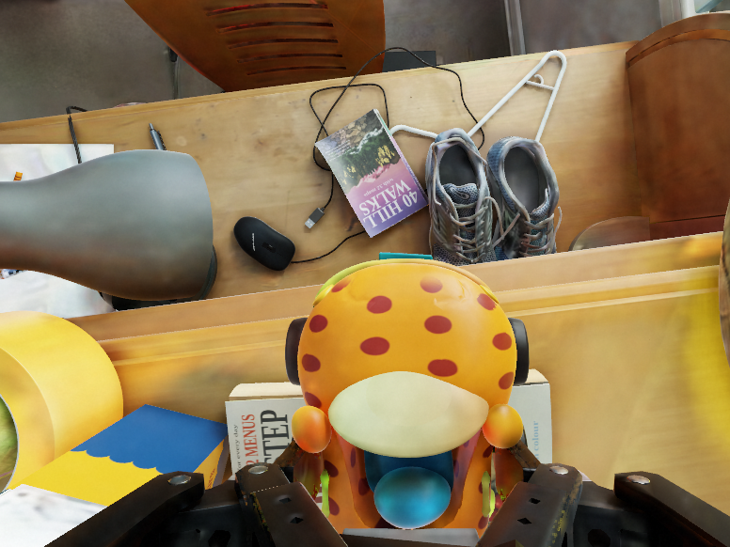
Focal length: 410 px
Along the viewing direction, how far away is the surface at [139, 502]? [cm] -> The surface at [139, 502] lies at roughly 9.9 centimeters from the camera.
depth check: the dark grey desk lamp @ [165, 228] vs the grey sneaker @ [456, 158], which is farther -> For the dark grey desk lamp @ [165, 228] versus the grey sneaker @ [456, 158], the deeper object is the grey sneaker.
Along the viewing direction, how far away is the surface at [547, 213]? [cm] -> The range from the camera to the surface at [547, 213] is 53.7 centimeters.
